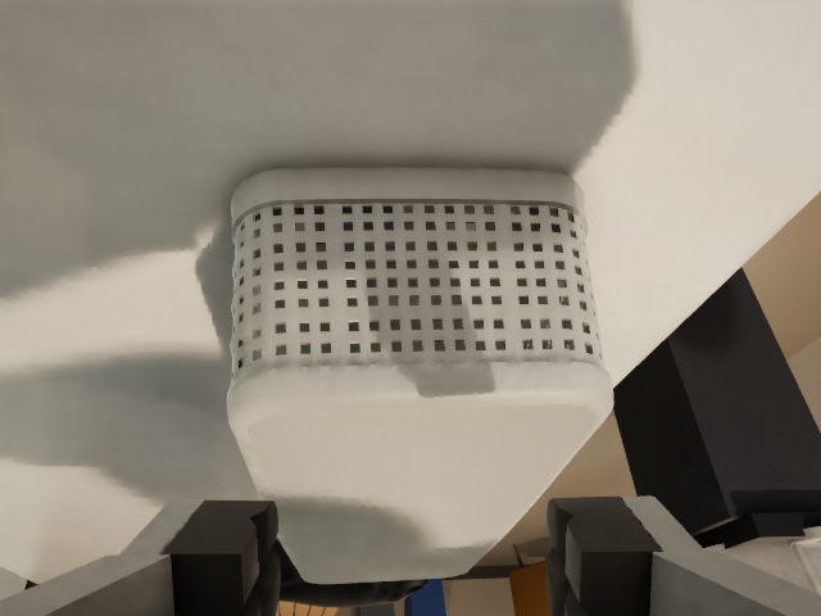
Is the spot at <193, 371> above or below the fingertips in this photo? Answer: In the photo, the spot at <193, 371> is above the fingertips.
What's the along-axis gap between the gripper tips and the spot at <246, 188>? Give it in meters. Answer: I'd say 0.065m.
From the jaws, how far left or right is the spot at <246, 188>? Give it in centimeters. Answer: Should be 4.2cm to the left.
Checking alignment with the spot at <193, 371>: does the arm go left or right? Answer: Left, no doubt.
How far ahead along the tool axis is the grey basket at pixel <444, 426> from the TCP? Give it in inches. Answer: Approx. 1.7in.
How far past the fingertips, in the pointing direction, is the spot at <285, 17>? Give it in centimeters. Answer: About 3.8cm.
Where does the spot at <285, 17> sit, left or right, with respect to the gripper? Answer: Going by the photo, left.
